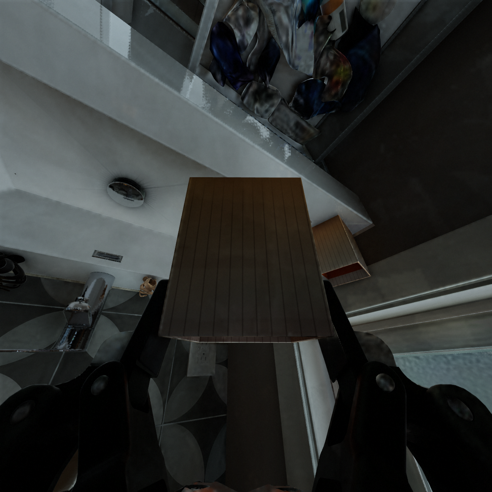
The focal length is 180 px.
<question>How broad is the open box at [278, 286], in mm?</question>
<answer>69 millimeters</answer>
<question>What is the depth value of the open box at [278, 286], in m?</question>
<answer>0.080 meters</answer>
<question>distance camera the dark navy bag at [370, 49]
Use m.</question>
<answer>0.292 meters</answer>
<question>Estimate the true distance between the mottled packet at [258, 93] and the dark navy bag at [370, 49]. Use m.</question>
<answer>0.185 meters</answer>
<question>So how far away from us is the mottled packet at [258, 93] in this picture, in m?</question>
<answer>0.329 meters</answer>
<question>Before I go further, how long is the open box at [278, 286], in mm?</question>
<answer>113 millimeters</answer>
